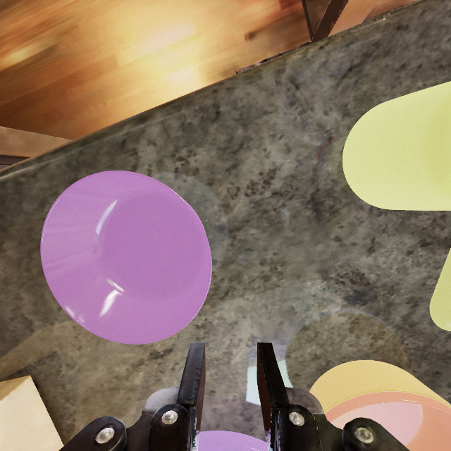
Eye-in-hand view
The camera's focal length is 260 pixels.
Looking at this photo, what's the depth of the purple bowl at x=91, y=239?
Depth: 21.8 cm.
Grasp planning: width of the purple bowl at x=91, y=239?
Just about 12.1 cm.
